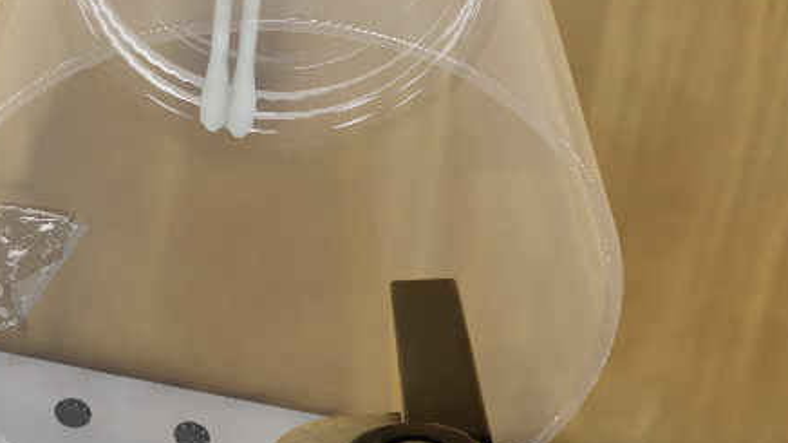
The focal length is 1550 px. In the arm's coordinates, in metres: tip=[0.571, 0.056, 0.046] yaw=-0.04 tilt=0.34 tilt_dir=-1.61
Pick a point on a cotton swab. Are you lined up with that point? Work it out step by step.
Cotton swab: at (243, 84)
Spot straight below the gripper: (601, 222)
Error right in the picture ≈ -0.048 m
Error up in the picture ≈ -0.037 m, after correcting for the viewing angle (in raw pixels, the point is above the landing spot)
Picture right, in the arm's axes = (cos(yaw), sin(yaw)) = (cos(-0.04), sin(-0.04)) = (0.999, -0.040)
Picture up, in the arm's axes = (-sin(yaw), cos(yaw)) = (0.040, 0.999)
Move = error right × picture right + error up × picture up = -0.048 × (0.999, -0.040) + (-0.037) × (0.040, 0.999) = (-0.049, -0.035) m
Goal = tip + move = (0.571, 0.056) + (-0.049, -0.035) = (0.522, 0.021) m
Distance to move = √((-0.049)² + (-0.035)²) = 0.060 m
Lined up (within 0.02 m)? 0.060 ≥ 0.02, so no
